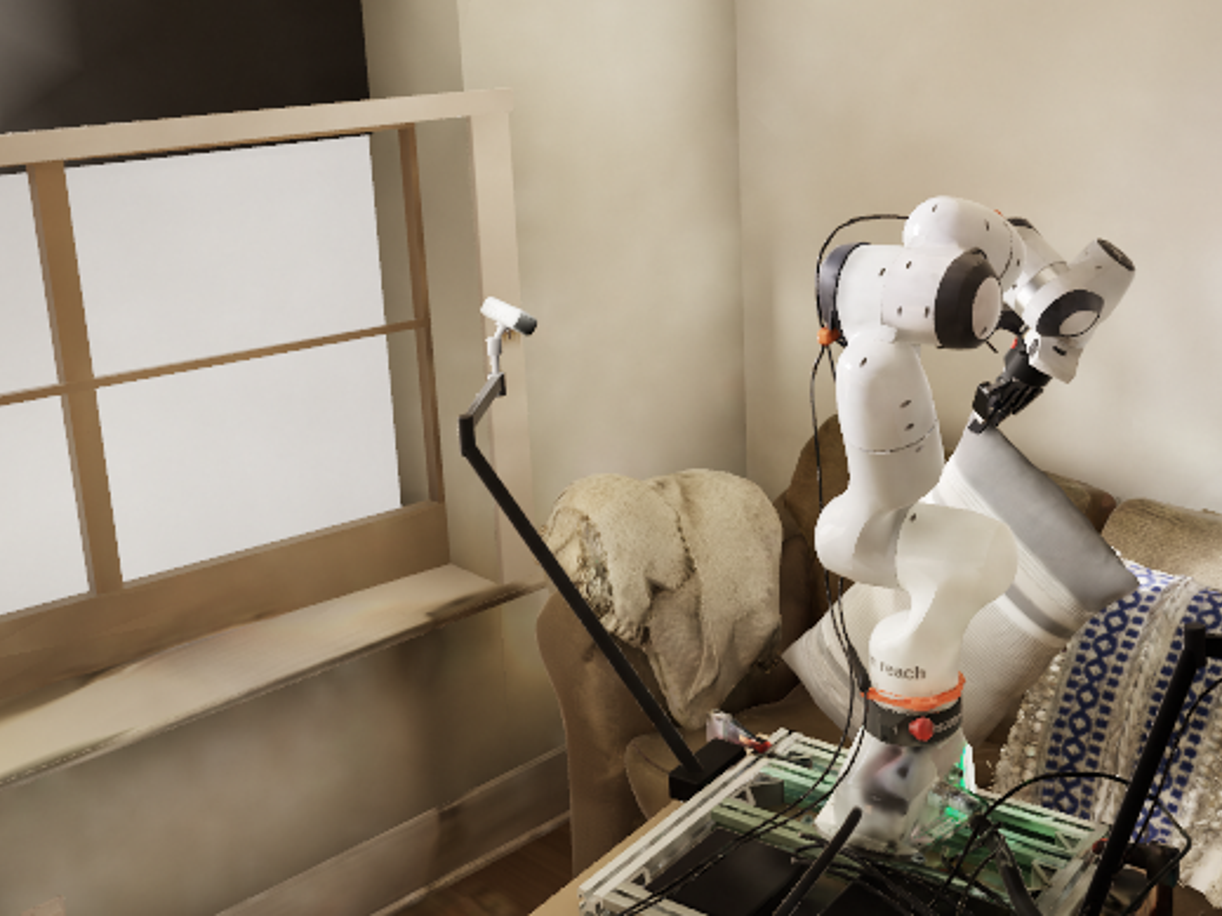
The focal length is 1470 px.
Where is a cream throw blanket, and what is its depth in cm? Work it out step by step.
Location: (691, 566)
Edge pixels: (617, 473), (769, 670)
Apparent size = √((769 - 617)² + (670 - 473)²) = 249 px
True size ≈ 47.4 cm
Distance from the camera = focal length · true size / apparent size = 1470 · 47.4 / 249 = 279.8 cm
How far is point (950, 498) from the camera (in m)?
2.18
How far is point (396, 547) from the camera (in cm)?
308.1
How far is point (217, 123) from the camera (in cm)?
243.9
